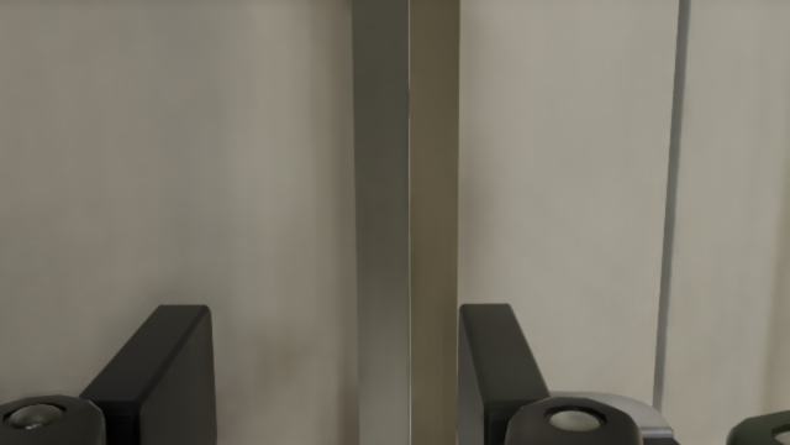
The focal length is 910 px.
Is my end effector aligned on the spot at 52,59 inside 0.9 inches? (yes/no)

No.

Is my end effector aligned on the spot at 80,198 inside 0.79 inches? (yes/no)

No.

What lateral offset separates the spot at 694,148 from the gripper's fingertips?

3.9 inches to the right.

tcp to the spot at 80,198 along the approach axis, how far

0.3 inches.

the depth at the spot at 52,59?

4.9 inches.

